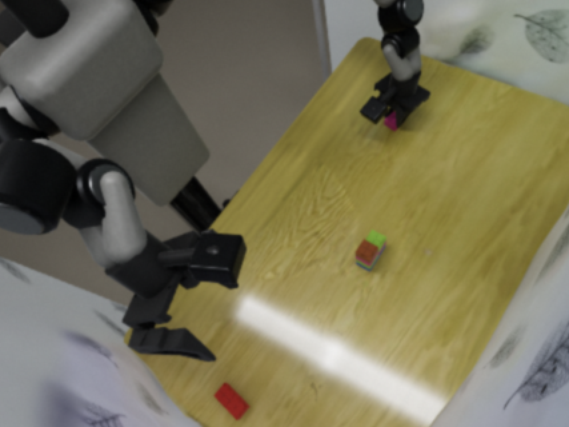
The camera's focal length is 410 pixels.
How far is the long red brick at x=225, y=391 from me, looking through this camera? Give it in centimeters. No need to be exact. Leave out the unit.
77
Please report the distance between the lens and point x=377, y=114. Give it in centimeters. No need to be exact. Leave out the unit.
84
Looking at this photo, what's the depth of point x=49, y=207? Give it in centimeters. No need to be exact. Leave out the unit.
31
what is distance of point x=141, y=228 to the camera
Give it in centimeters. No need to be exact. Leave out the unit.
37
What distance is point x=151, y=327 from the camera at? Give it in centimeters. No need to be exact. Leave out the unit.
41
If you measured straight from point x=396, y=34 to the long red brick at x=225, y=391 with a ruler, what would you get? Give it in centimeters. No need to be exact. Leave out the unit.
75
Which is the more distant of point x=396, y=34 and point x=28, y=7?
point x=396, y=34
